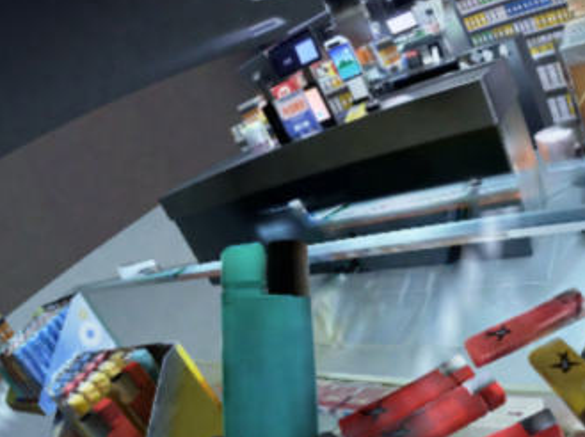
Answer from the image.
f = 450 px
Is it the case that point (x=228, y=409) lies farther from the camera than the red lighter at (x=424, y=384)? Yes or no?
No.

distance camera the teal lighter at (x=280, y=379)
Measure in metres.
0.101 metres.

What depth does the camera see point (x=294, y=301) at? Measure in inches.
4.3 inches.

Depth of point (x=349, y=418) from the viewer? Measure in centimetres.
23.0 centimetres.

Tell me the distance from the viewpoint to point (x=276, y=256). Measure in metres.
0.116 metres.

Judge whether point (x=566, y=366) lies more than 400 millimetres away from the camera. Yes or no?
No.

